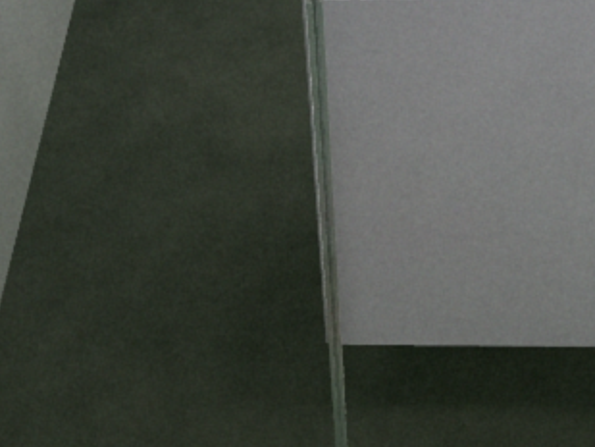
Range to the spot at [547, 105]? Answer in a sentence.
The camera is separated from the spot at [547, 105] by 2.30 m.
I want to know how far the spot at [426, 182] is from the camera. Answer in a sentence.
The z-distance from the camera to the spot at [426, 182] is 2.47 m.
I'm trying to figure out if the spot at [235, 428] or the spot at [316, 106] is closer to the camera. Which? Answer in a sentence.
Between the spot at [235, 428] and the spot at [316, 106], the one closer to the camera is the spot at [316, 106].
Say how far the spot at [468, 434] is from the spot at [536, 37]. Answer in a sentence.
The distance from the spot at [468, 434] to the spot at [536, 37] is 1.61 m.
